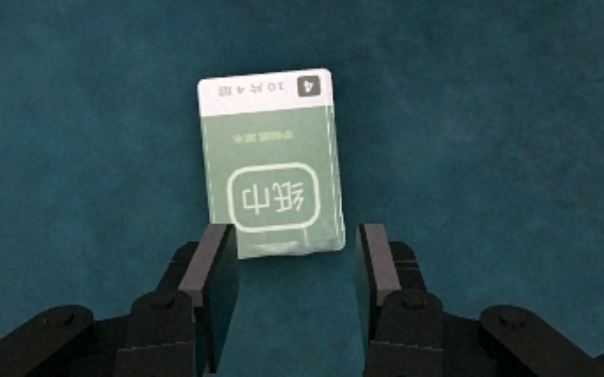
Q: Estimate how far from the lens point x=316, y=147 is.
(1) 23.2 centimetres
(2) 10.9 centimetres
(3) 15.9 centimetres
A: 1
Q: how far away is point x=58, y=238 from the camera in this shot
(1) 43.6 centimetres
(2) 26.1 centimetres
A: 2
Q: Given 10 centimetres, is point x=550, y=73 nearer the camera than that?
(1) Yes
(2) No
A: 2
